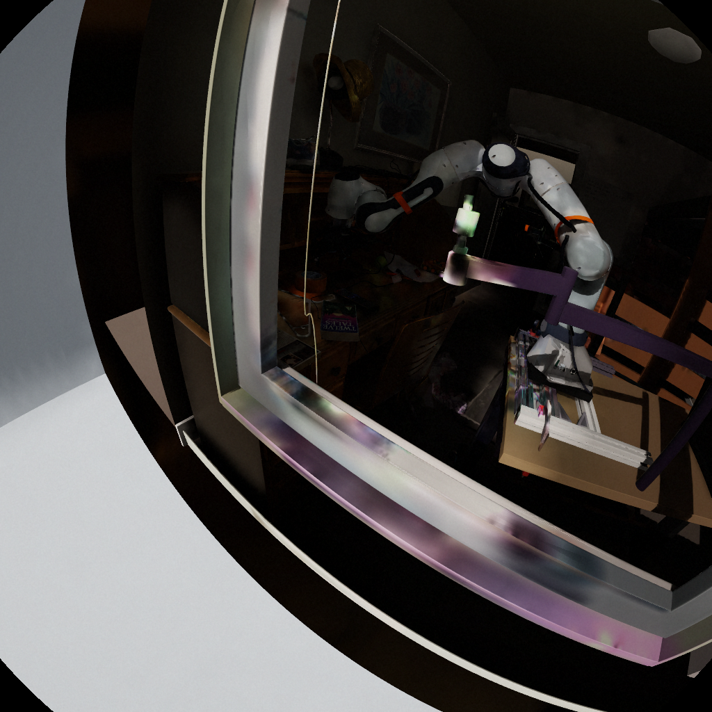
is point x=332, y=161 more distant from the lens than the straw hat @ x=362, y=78 Yes
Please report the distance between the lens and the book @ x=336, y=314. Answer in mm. Approx. 930mm
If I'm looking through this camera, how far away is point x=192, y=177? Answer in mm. Approx. 633mm
